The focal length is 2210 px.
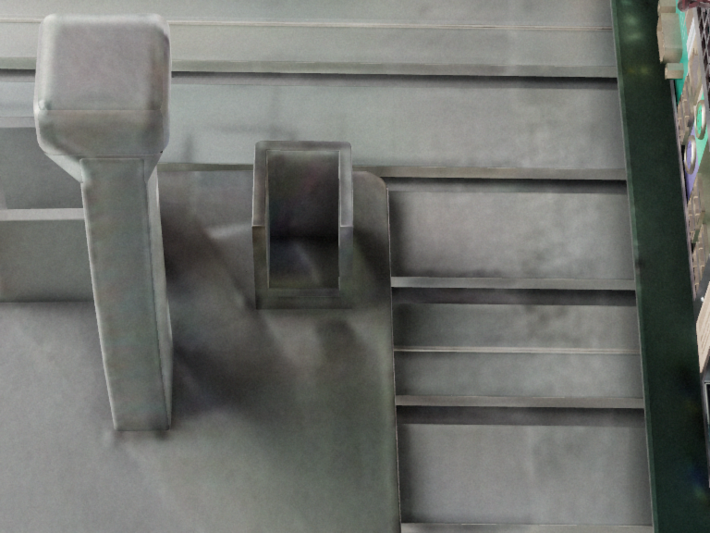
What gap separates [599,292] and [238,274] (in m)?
0.107

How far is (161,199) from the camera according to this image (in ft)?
2.116

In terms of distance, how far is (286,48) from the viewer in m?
0.688

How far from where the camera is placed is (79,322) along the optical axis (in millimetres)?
620

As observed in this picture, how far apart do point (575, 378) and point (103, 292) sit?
5.81 inches

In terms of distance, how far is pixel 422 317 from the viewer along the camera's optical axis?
631 mm

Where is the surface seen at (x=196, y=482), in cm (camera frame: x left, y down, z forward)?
(4.3, 5.8, 59.2)

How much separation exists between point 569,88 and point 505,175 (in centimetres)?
4.4

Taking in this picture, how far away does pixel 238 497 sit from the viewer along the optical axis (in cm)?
59.0

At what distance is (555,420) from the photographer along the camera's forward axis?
0.622m

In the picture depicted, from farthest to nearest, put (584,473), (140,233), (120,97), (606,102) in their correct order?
(606,102) → (584,473) → (140,233) → (120,97)

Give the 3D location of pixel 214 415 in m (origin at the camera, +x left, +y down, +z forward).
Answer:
(0.038, 0.041, 0.604)

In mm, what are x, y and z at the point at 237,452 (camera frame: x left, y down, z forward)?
(32, 50, 598)

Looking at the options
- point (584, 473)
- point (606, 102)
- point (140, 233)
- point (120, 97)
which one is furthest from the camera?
point (606, 102)

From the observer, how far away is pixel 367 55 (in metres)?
0.687

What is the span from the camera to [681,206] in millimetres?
635

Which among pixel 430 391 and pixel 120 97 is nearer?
pixel 120 97

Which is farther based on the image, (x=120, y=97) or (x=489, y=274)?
(x=489, y=274)

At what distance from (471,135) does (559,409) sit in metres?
0.095

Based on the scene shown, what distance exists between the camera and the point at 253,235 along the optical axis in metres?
0.595

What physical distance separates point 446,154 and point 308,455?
0.380 feet
